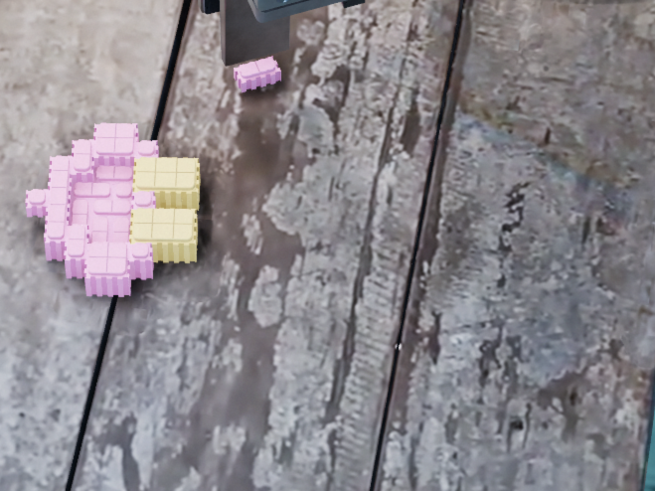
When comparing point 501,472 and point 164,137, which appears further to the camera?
point 164,137

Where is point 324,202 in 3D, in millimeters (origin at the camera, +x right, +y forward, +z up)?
(-1, 1254, 15)

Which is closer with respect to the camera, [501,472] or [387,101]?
[501,472]

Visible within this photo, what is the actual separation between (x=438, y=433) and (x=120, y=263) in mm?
122

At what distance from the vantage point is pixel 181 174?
1245 millimetres

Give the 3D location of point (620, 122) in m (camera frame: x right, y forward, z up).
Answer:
(0.102, 1.274, 0.043)

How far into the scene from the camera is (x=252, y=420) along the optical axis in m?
1.201

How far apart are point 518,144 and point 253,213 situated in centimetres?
9.6

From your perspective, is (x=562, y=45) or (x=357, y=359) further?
(x=562, y=45)

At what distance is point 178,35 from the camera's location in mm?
1303

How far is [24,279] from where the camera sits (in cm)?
123.4

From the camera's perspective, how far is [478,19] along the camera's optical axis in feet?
4.268

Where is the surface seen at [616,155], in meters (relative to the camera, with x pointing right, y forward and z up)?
(0.100, 1.266, 0.031)

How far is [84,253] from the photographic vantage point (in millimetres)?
1227

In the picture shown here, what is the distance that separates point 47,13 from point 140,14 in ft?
0.109

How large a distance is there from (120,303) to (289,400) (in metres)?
0.069

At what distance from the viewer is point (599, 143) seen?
1269mm

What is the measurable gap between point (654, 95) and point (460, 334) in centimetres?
12.3

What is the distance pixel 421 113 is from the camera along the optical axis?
1276 millimetres

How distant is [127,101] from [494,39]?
0.433 ft

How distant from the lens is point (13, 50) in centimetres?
129.2
